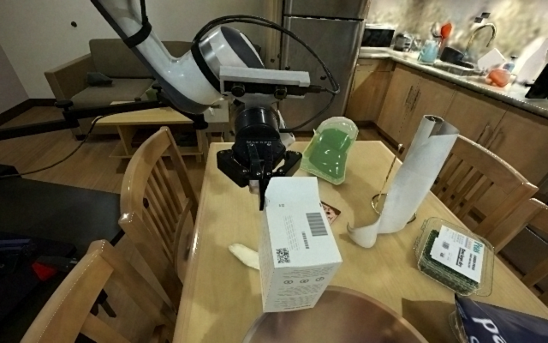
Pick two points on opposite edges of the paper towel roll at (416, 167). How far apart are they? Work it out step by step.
Physical size ≈ 34.7 cm
Edge pixels: (361, 246), (448, 123)
Size in pixels = sqrt((448 - 361)^2 + (246 - 123)^2) = 151 px
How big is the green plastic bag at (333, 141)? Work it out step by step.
Physical size ≈ 22.2 cm
Edge pixels: (318, 176), (345, 117)
Size in pixels = sqrt((345 - 318)^2 + (176 - 117)^2) = 65 px
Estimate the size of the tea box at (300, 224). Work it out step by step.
Physical size ≈ 17.4 cm
Edge pixels: (300, 176), (300, 310)
Size in pixels = 310 - 176 = 134 px
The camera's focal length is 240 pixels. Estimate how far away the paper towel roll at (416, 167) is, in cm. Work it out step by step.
Depth = focal length * physical size / size in pixels = 240 * 34.7 / 151 = 55.2 cm
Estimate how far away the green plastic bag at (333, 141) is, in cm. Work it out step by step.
Depth = focal length * physical size / size in pixels = 240 * 22.2 / 65 = 82.0 cm
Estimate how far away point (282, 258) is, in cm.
23.1
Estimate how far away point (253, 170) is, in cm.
32.1
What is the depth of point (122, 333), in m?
1.067
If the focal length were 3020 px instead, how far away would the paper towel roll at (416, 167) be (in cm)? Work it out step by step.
Depth = focal length * physical size / size in pixels = 3020 * 34.7 / 151 = 694.0 cm
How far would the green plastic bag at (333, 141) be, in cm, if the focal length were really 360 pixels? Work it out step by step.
Depth = focal length * physical size / size in pixels = 360 * 22.2 / 65 = 123.0 cm
